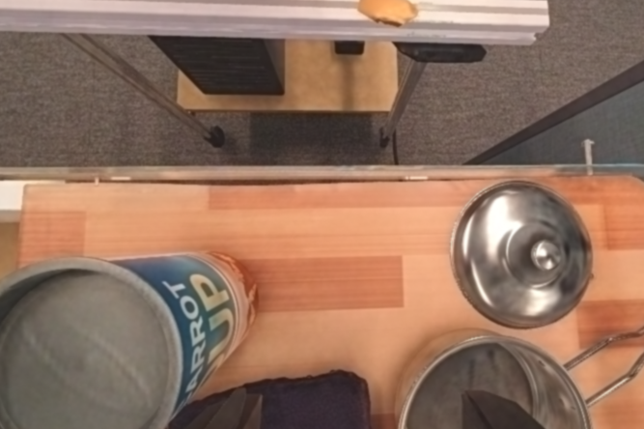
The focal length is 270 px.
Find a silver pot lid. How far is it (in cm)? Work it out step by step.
Location: (499, 250)
Edges: (521, 180), (521, 329)
Size in the image = 329 - 180 = 149 px
Real size ≈ 8.9 cm
Distance from the camera = focal length * real size / size in the image = 270 * 8.9 / 149 = 16.1 cm
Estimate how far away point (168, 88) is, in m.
0.69
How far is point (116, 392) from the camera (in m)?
0.08
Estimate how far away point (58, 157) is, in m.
0.66
